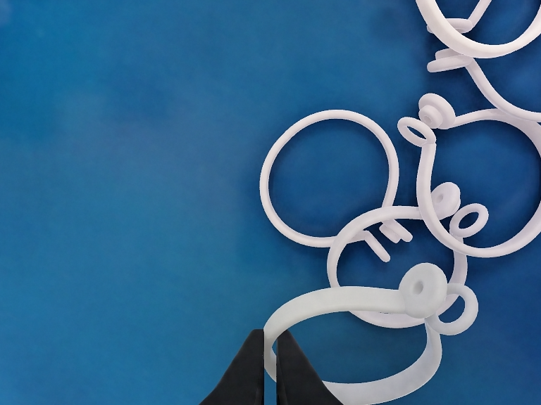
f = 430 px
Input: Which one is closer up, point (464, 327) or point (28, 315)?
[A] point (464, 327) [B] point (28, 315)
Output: [A] point (464, 327)
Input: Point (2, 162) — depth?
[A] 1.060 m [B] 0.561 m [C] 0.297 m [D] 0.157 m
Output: [D] 0.157 m
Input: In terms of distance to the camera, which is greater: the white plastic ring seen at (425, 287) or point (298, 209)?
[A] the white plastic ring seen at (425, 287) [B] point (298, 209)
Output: [B] point (298, 209)
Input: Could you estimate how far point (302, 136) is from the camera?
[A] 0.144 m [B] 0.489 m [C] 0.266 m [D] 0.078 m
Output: [A] 0.144 m
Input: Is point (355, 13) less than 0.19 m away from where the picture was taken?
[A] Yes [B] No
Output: [A] Yes
